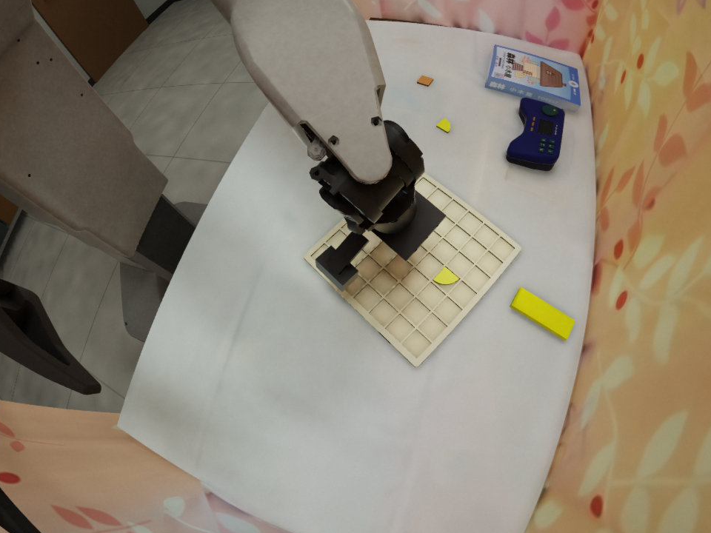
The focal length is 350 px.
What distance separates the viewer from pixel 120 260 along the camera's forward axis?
855 mm

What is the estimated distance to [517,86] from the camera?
543 mm

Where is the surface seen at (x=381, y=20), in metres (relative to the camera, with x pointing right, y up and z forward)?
(0.068, 0.609, 0.715)

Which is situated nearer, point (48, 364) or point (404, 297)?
point (48, 364)

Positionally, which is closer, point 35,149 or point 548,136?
point 35,149

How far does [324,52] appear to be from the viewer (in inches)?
7.88

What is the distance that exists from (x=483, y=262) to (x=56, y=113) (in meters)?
0.62

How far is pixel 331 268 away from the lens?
372mm

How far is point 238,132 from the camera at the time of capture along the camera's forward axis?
1.65m

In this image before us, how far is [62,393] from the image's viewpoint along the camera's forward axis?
4.078ft

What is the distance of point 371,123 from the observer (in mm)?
210

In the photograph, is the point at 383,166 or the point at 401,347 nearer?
the point at 383,166

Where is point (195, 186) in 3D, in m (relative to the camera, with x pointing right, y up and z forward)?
(-0.776, 0.389, 1.550)

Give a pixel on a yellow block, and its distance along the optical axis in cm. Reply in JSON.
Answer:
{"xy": [532, 312], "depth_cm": 41.2}

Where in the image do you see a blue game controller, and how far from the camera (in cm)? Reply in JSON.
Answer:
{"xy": [522, 149], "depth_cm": 47.7}

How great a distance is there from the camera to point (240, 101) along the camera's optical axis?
68.74 inches

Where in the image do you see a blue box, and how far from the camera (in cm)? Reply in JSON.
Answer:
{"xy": [554, 78], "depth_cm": 54.0}

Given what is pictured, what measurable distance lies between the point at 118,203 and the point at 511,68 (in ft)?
2.46

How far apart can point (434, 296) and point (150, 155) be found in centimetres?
192.6

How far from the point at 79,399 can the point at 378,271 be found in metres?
1.67
